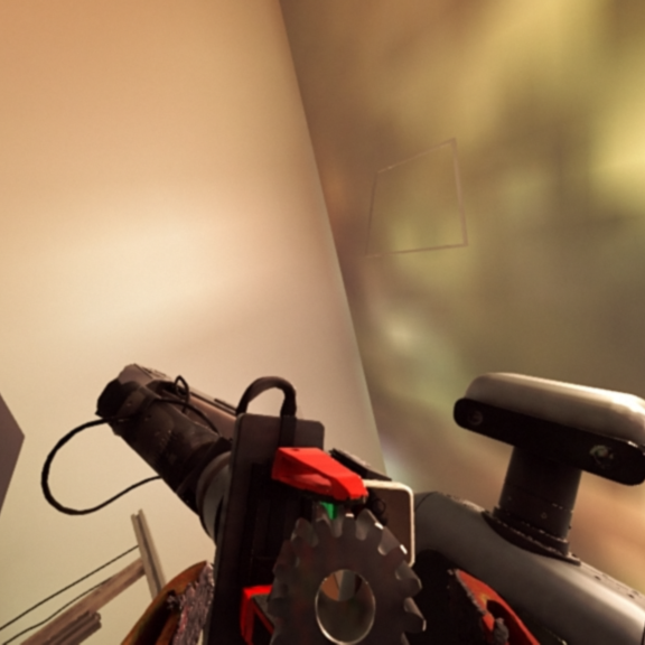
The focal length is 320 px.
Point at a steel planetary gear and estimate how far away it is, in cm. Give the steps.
Location: (301, 571)
Edge pixels: (273, 574), (415, 574)
Size in the image = 415 − 273 = 142 px
Physical size ≈ 4.0 cm
Depth = focal length × physical size ÷ size in the image = 320 × 4.0 ÷ 142 = 9.0 cm
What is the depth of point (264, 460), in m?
0.171
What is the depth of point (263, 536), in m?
0.160
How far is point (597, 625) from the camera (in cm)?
25.0
